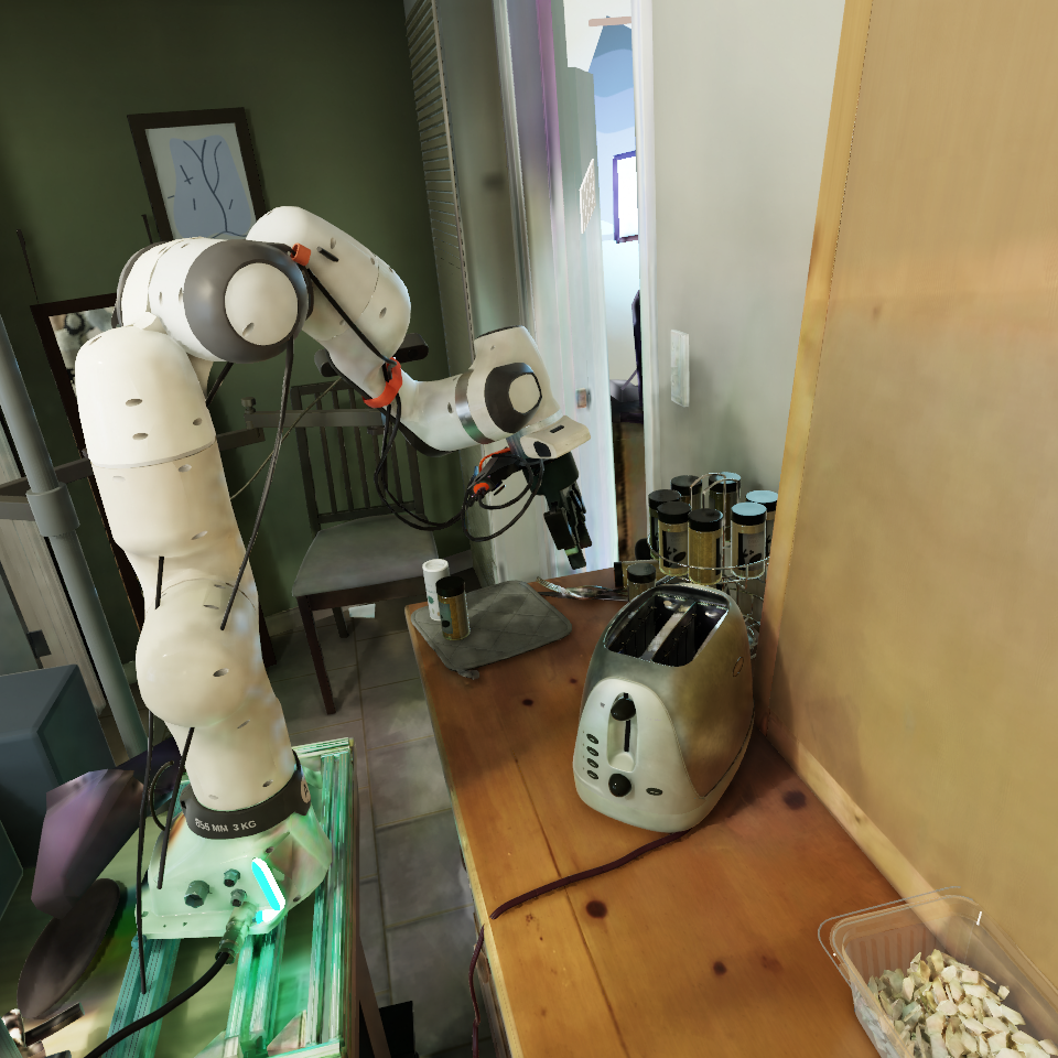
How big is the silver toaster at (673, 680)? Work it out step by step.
True size ≈ 28.5 cm
Edge pixels: (644, 828), (692, 584)
Size in the image = √((692 - 644)² + (828 - 584)²) = 249 px
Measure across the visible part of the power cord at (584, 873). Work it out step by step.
True size ≈ 22.4 cm
Edge pixels: (491, 913), (689, 830)
Size in the image = √((689 - 491)² + (913 - 830)²) = 215 px
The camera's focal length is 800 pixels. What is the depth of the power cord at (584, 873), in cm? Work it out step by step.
Depth = focal length · true size / size in the image = 800 · 22.4 / 215 = 83.3 cm
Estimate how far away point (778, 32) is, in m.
0.921
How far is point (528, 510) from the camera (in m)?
2.643
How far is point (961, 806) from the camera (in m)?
0.667
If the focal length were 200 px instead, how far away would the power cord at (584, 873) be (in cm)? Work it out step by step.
Depth = focal length · true size / size in the image = 200 · 22.4 / 215 = 20.8 cm
